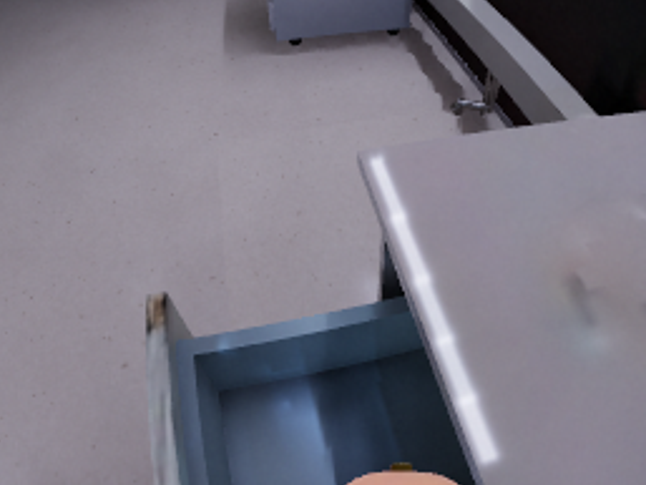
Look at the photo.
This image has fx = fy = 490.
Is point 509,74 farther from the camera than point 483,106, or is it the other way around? point 483,106
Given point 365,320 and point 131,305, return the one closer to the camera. point 365,320
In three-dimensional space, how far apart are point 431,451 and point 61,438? 1.05 meters
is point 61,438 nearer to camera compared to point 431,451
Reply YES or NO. NO
